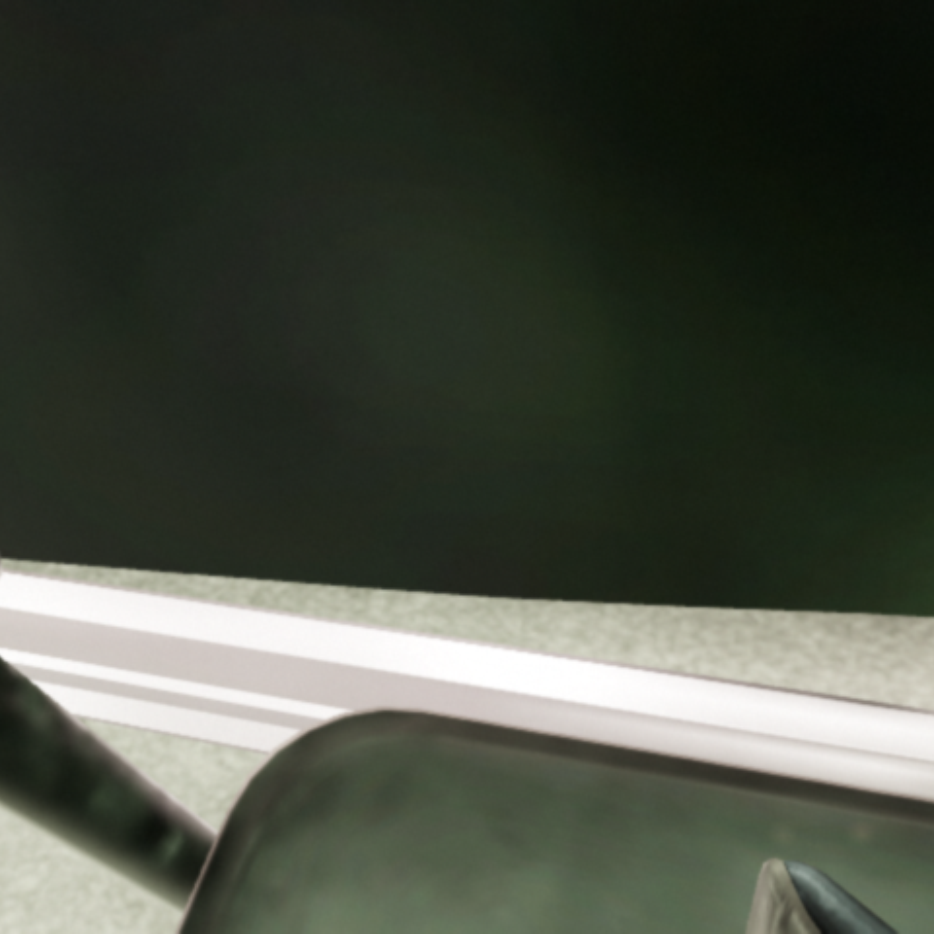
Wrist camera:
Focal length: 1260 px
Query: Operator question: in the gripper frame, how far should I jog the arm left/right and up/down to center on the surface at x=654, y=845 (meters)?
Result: Right 0.059m and down 0.096m.
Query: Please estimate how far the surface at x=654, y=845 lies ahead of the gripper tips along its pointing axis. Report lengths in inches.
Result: 4.4in.
